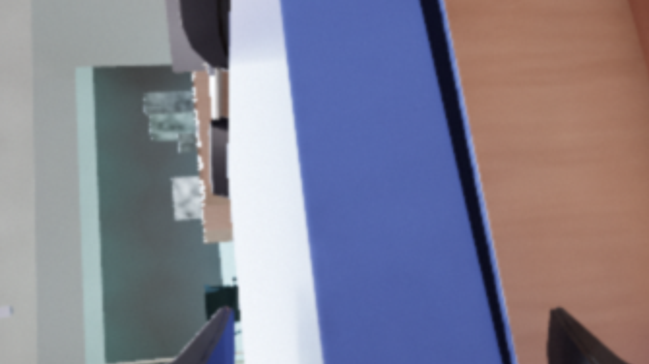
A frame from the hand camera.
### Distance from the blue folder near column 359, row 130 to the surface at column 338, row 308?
3.9 centimetres

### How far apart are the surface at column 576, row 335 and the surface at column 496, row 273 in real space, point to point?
2.5 centimetres

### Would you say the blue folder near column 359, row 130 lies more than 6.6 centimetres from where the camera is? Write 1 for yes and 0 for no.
1

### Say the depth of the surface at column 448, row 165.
16.1 centimetres

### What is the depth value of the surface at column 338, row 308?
14.5 centimetres

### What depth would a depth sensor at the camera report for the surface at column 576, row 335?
16.0 centimetres

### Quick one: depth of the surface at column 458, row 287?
15.0 centimetres

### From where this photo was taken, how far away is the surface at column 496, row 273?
15.2 centimetres

